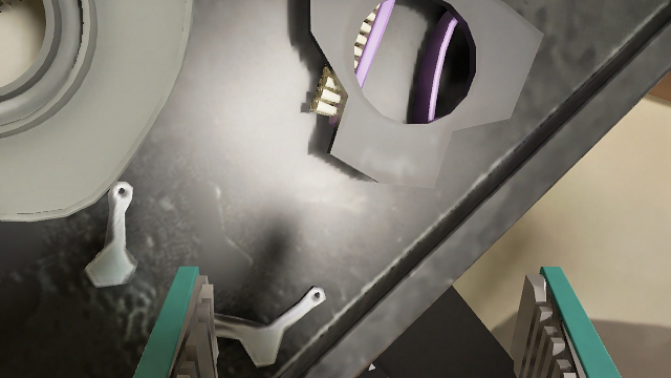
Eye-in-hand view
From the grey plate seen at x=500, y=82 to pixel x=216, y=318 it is 0.16 m.
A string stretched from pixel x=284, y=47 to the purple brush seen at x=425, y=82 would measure 0.06 m.
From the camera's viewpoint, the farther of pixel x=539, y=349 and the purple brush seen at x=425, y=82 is the purple brush seen at x=425, y=82.
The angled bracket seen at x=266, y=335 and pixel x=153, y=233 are 0.07 m apart.
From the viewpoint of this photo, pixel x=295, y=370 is 0.28 m away.
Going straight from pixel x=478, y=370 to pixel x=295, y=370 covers 0.66 m.
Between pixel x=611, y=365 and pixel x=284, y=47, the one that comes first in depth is pixel x=611, y=365.
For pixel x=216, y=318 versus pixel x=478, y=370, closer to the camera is pixel x=216, y=318.
